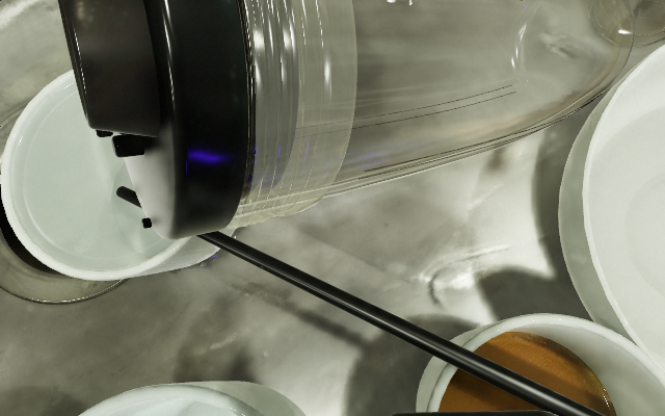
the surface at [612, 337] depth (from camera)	149 mm
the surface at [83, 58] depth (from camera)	78 mm
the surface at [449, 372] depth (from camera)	149 mm
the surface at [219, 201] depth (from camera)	100 mm
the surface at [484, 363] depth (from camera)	143 mm
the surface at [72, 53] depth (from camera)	87 mm
